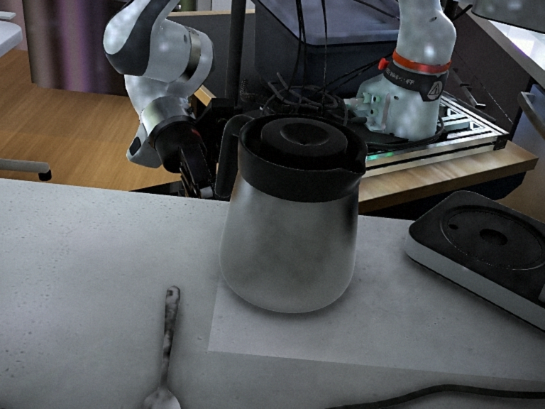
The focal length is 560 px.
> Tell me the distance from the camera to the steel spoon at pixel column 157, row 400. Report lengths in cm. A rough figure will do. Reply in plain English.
49cm, roughly.
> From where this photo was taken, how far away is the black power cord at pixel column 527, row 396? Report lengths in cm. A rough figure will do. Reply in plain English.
About 53cm.
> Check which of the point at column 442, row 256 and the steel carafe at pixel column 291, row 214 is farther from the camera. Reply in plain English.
It's the point at column 442, row 256.
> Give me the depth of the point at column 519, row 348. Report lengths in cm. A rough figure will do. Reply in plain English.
Estimated at 61cm.
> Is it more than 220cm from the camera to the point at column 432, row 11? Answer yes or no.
No
